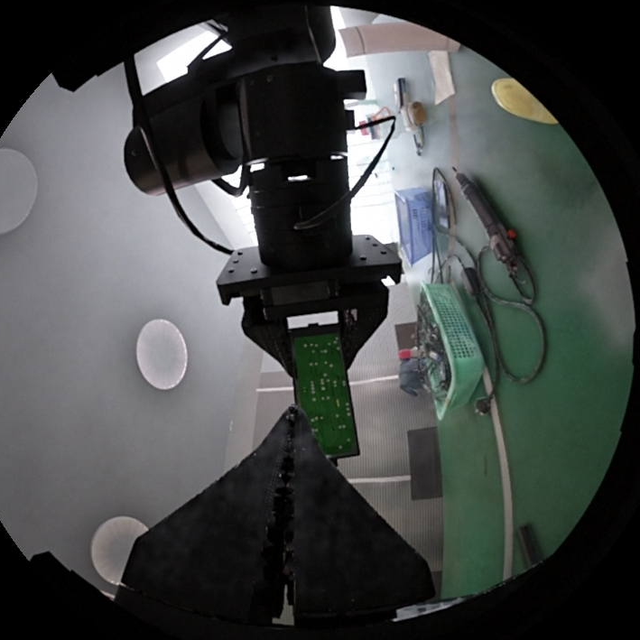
From the camera, how far is the blue plastic basket at pixel 416,236 (centimeters)? Answer in a sentence.
The z-distance from the camera to the blue plastic basket at pixel 416,236 is 84.3 cm.
From the camera, how far is the dark electric screwdriver at pixel 509,250 (centimeters)? Answer in a sentence.
In camera coordinates, the dark electric screwdriver at pixel 509,250 has a depth of 31.8 cm.
The spot at 349,515 and the spot at 132,158: which of them is farther from the lens? Answer in a sentence.
Comparing how far the spot at 349,515 and the spot at 132,158 are from the camera, the farther is the spot at 132,158.
